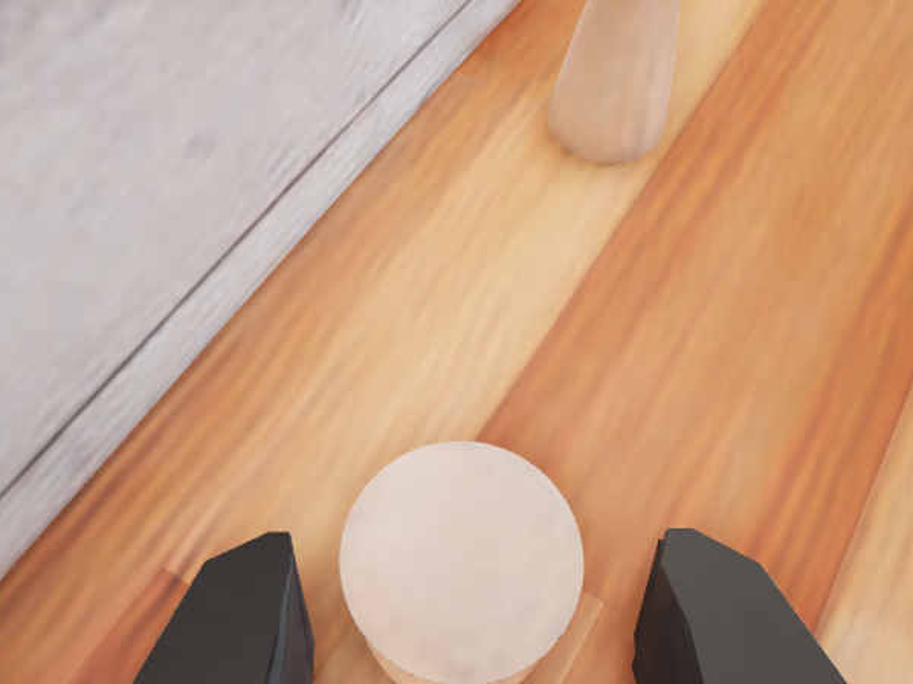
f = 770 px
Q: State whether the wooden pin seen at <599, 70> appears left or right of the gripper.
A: right
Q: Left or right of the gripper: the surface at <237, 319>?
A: left
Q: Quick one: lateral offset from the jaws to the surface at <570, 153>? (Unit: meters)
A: 0.022m to the right
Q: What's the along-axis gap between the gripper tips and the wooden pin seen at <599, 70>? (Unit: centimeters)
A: roughly 8.4cm
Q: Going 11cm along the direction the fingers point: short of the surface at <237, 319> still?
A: no
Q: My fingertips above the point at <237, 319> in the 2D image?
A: no
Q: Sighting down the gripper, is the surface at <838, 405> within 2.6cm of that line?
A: no
